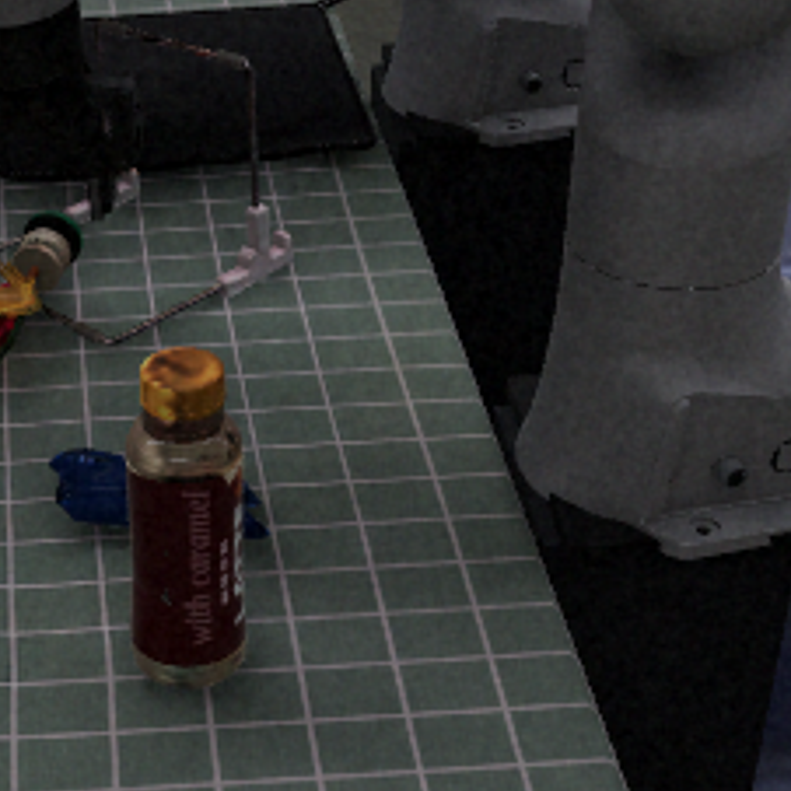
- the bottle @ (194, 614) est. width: 5 centimetres
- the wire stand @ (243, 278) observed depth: 133 centimetres
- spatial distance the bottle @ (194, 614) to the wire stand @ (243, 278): 40 centimetres
